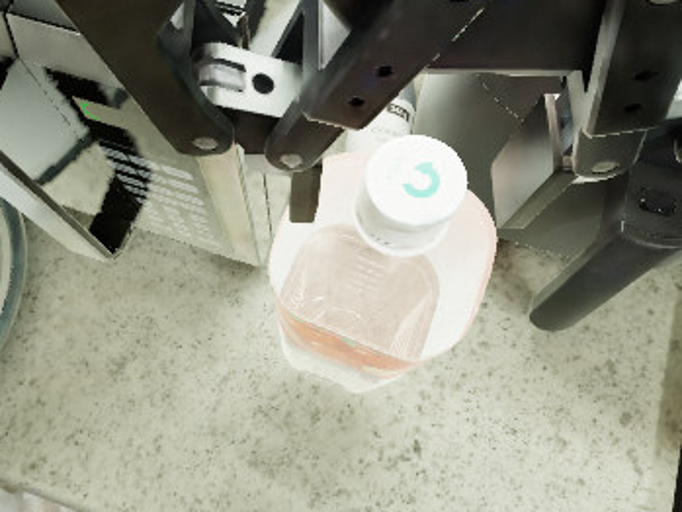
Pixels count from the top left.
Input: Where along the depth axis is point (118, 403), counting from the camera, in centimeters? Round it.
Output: 42 cm
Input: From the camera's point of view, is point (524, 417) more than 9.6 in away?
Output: yep
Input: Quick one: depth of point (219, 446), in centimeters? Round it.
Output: 42 cm
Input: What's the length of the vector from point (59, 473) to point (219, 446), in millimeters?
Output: 129 mm
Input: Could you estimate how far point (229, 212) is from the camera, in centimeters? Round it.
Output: 32 cm
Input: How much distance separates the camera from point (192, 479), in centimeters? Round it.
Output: 41 cm
